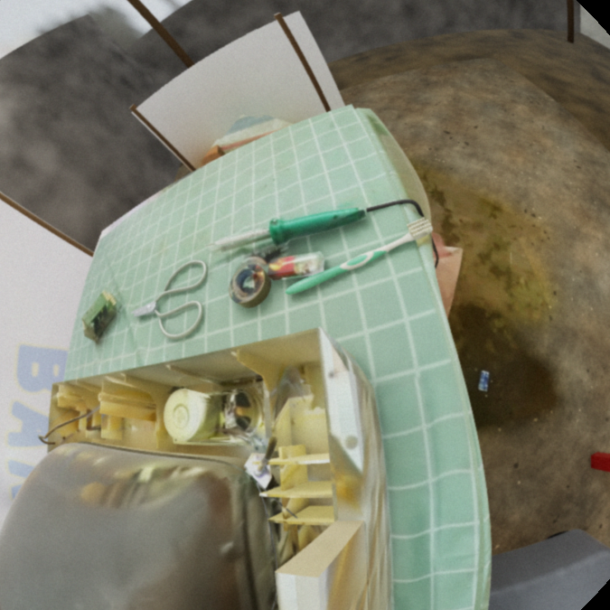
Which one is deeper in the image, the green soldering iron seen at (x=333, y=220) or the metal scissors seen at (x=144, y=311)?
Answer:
The metal scissors
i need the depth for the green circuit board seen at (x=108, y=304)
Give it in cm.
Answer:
50.7 cm
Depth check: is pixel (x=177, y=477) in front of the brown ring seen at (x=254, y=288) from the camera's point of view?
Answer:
Yes
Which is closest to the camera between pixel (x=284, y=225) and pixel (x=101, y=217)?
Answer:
Pixel (x=284, y=225)
